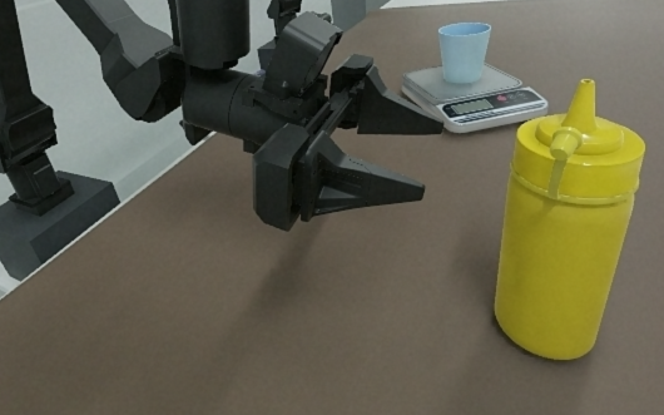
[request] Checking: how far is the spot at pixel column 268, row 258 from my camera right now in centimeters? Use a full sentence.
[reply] From the viewpoint of this photo, the spot at pixel column 268, row 258 is 44.5 cm away.
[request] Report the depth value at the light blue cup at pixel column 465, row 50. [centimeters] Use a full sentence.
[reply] The z-distance from the camera to the light blue cup at pixel column 465, row 50 is 63.3 cm.
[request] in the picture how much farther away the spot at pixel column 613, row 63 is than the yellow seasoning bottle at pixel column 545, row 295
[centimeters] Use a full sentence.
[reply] The spot at pixel column 613, row 63 sits deeper in the scene than the yellow seasoning bottle at pixel column 545, row 295, by 45.5 cm.
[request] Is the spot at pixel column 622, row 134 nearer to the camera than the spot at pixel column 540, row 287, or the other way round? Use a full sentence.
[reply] Looking at the spot at pixel column 540, row 287 and the spot at pixel column 622, row 134, what sits nearer the lens is the spot at pixel column 622, row 134.
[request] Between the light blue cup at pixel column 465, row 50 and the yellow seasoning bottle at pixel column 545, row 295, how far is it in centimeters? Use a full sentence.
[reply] From the yellow seasoning bottle at pixel column 545, row 295 to the light blue cup at pixel column 465, row 50 it is 44.6 cm.
